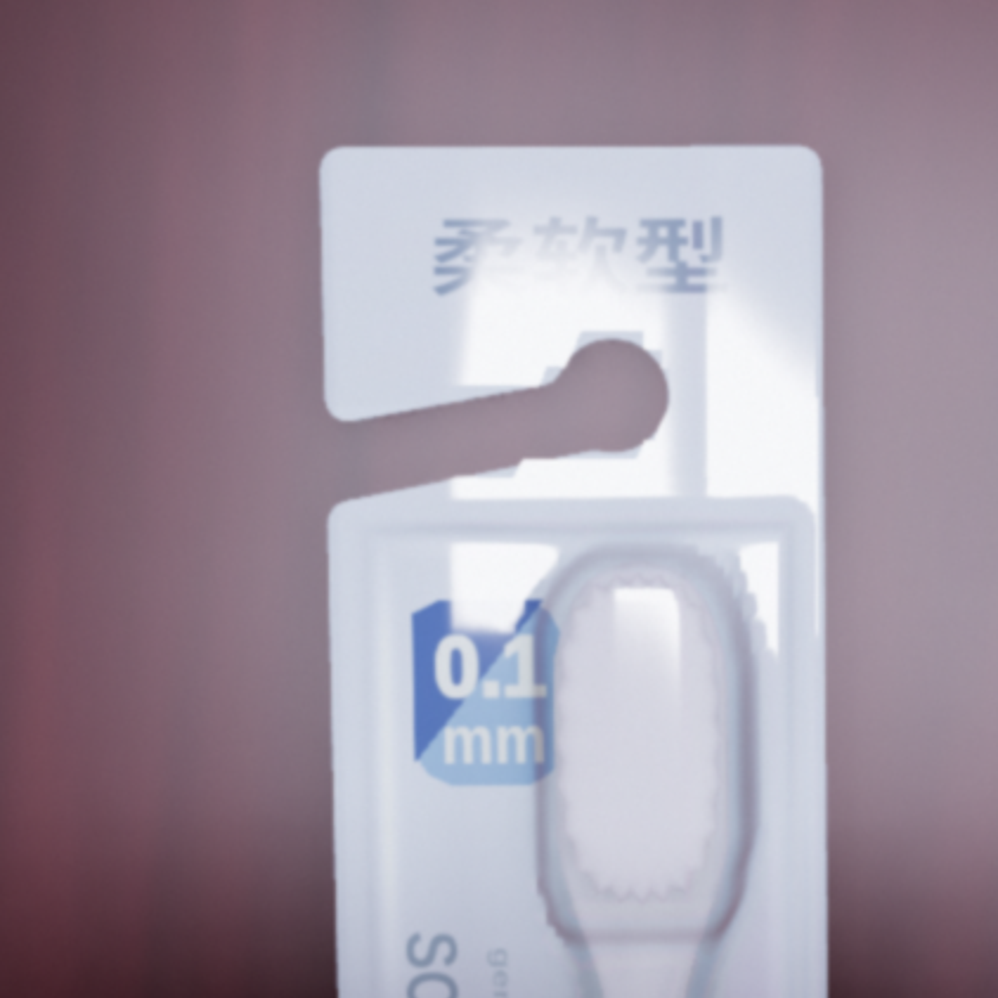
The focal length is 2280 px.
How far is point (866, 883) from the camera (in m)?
0.190
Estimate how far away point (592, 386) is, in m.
0.186
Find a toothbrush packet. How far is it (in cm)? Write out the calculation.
Pixel: (535, 809)
Endpoints: (336, 850), (825, 847)
Span in pixels = sqrt((825 - 336)**2 + (850 - 847)**2) = 489 px
Physical span ~ 4.0 cm
Distance = focal length * physical span / span in pixels = 2280 * 4.0 / 489 = 18.7 cm
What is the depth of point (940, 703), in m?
0.189
